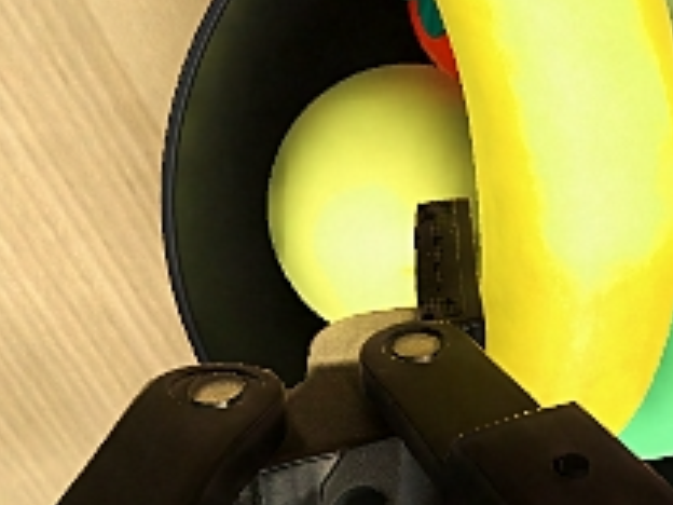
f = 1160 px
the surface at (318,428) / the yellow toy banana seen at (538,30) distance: 8.2 cm
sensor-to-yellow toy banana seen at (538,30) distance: 16.9 cm
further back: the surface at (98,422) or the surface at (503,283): the surface at (98,422)
